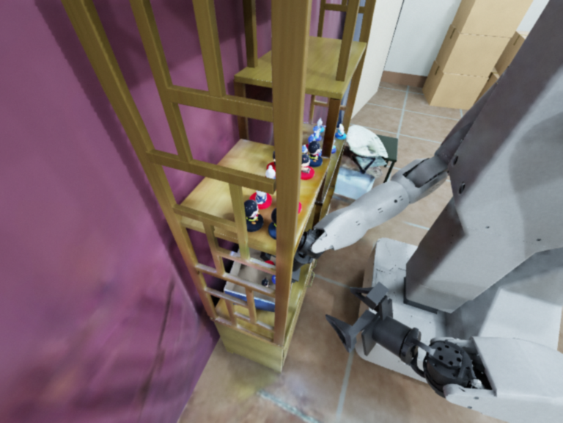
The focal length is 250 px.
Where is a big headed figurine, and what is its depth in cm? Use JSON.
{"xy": [314, 144], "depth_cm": 55.8}
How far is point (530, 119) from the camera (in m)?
0.424
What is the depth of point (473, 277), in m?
0.715
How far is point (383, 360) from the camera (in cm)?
94.3
